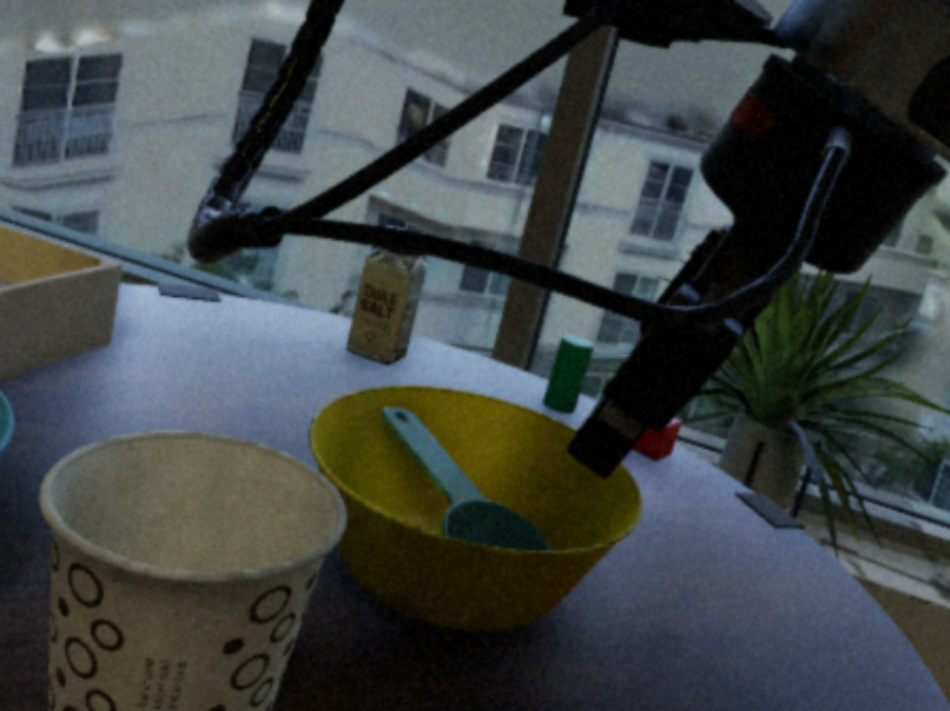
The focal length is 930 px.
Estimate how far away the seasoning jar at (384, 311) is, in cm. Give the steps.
Real span: about 9.3 cm
Edges: (373, 360), (398, 253)
Span in the image = sqrt((398 - 373)^2 + (360 - 253)^2) = 110 px
Distance = focal length * real span / span in the image = 930 * 9.3 / 110 = 78.6 cm
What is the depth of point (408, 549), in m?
0.408
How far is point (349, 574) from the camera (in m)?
0.468
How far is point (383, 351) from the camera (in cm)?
76.8
